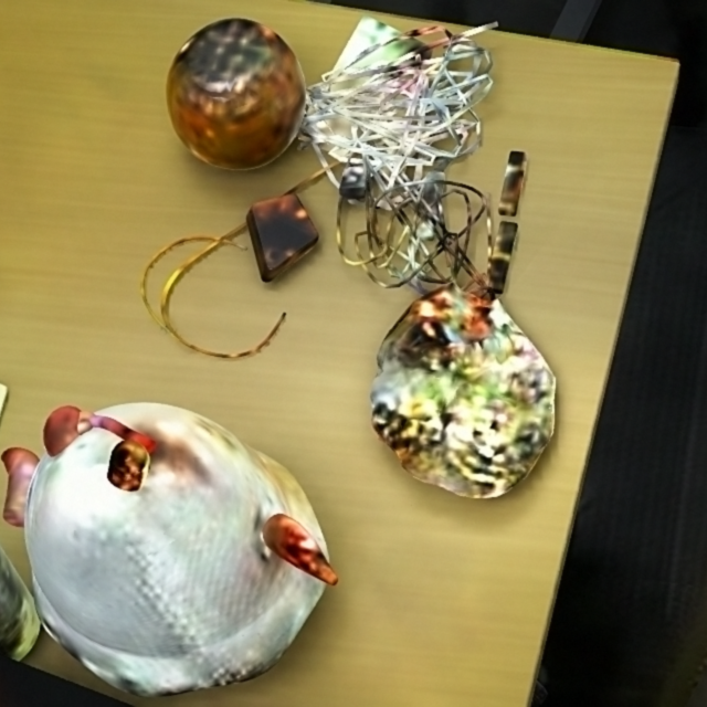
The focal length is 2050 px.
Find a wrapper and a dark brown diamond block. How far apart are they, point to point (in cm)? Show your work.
Wrapper: at (466, 411), depth ~ 144.8 cm
Dark brown diamond block: at (285, 223), depth ~ 156.6 cm
Difference in the image plane ~ 19.5 cm
Depth difference = 156.6 - 144.8 = 11.8 cm
Straight-line distance = sqrt(difference in the image plane**2 + depth difference**2) = sqrt(19.5**2 + 11.8**2) = 22.8 cm
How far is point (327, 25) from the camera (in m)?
1.68
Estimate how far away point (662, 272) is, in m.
2.42
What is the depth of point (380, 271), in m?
1.55
